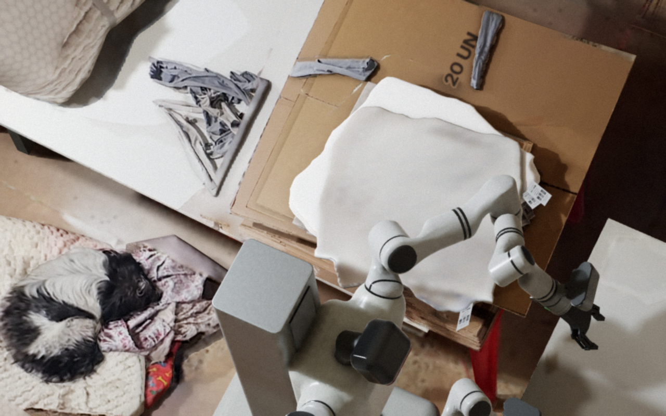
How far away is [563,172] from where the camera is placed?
412.1 centimetres

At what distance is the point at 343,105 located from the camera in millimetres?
4238

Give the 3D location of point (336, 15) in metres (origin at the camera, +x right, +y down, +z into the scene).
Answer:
(0.009, -0.485, 4.355)

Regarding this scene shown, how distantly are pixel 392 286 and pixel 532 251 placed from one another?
1.693 feet

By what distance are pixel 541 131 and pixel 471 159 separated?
0.721 ft

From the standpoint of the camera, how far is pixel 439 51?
4284 mm

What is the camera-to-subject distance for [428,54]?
168.56 inches

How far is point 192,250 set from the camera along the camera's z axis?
4.95 meters

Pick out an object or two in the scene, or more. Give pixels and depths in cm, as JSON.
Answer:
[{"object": "grey fabric strip", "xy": [362, 69], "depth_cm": 425.8}, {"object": "pink patterned cloth", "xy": [172, 261], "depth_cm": 492.7}, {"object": "flattened carton", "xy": [259, 163], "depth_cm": 419.5}]

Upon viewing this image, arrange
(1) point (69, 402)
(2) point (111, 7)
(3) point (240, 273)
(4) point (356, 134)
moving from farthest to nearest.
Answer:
(1) point (69, 402)
(2) point (111, 7)
(4) point (356, 134)
(3) point (240, 273)

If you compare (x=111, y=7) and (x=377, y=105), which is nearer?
(x=377, y=105)

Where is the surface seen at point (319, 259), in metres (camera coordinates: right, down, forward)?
(-0.033, 0.125, 4.176)

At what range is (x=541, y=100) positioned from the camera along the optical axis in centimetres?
420.7

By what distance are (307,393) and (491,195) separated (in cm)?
56.8

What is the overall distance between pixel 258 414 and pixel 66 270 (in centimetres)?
102.6

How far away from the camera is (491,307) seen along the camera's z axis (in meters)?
4.09

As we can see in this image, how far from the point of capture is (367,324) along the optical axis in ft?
11.94

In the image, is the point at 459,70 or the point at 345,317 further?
the point at 459,70
